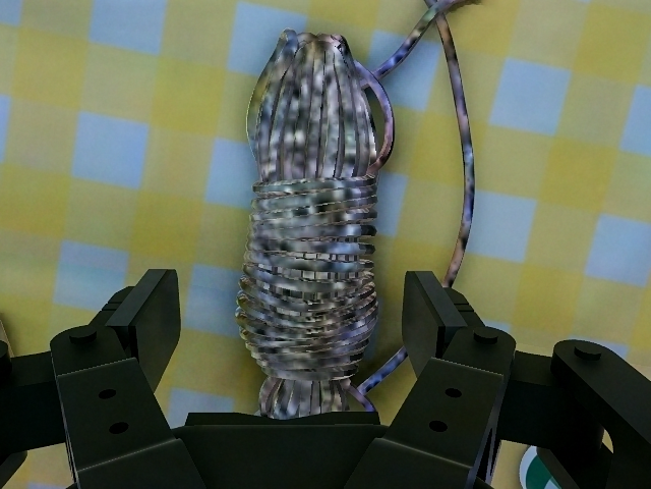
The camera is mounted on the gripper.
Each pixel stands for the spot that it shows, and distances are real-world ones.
The distance separating the spot at pixel (182, 285) and the spot at pixel (2, 357) is roughly 5.0 inches.
The distance separating the spot at pixel (587, 250) and the spot at pixel (120, 42) is roughly 8.3 inches.
The distance separating the spot at pixel (558, 199) and the spot at pixel (370, 293) is roughly 3.6 inches.
